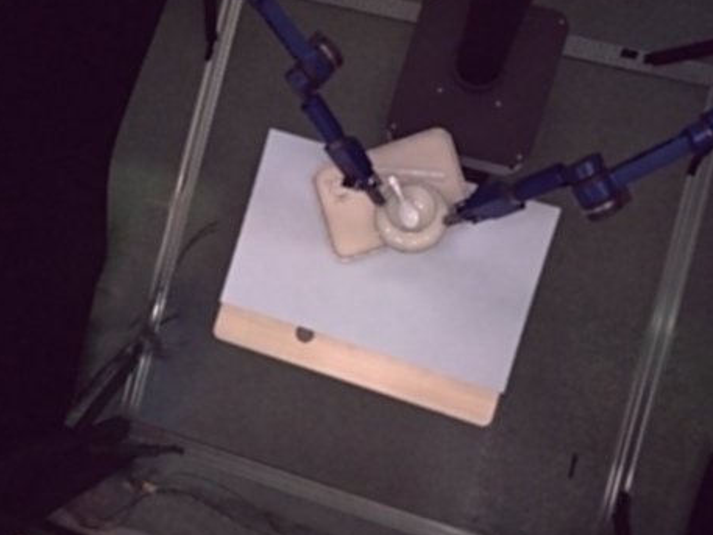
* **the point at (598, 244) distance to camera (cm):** 176
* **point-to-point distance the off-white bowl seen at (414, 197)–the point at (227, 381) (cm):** 125
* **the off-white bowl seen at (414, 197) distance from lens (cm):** 107
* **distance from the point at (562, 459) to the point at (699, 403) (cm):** 56
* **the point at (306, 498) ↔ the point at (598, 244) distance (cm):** 159
